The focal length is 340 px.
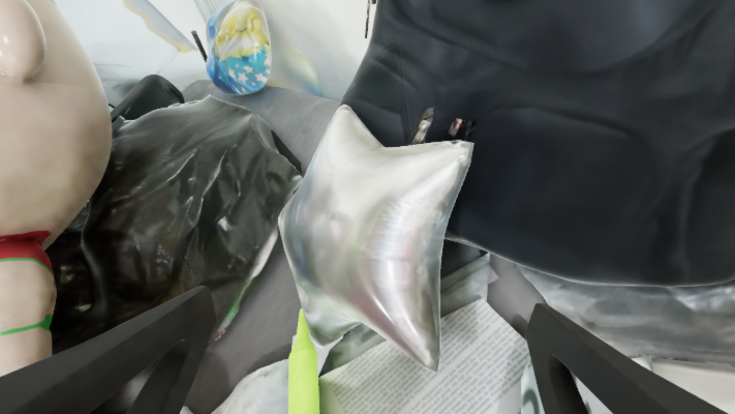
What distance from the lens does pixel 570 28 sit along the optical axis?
0.18m

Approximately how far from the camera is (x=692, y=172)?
5.26 inches

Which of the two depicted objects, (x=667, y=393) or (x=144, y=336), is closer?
(x=667, y=393)

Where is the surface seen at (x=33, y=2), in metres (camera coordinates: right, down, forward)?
(-0.300, -0.187, 0.335)

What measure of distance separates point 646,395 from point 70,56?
0.46m

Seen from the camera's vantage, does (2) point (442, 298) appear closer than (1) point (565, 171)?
No

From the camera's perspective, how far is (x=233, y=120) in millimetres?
501

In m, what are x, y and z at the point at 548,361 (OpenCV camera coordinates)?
(0.052, 0.044, 0.092)

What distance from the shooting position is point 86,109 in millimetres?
326

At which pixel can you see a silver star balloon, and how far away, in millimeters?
(376,242), 210 millimeters

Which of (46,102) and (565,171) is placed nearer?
(565,171)

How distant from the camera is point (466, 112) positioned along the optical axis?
0.727 feet

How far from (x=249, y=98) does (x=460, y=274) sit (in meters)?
0.57

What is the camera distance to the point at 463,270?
0.886 ft

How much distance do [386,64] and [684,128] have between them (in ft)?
0.65

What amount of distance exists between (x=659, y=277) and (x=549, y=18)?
6.09 inches

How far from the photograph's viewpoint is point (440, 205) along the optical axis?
200 millimetres

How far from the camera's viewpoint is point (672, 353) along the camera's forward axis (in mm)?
162
